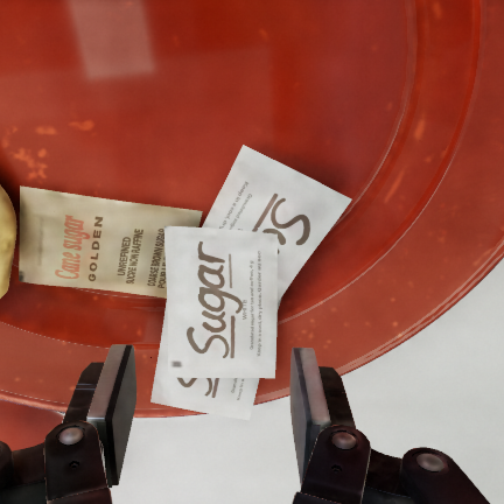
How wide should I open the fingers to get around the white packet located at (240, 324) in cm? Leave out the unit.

4.0

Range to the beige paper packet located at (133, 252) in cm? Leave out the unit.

21.1

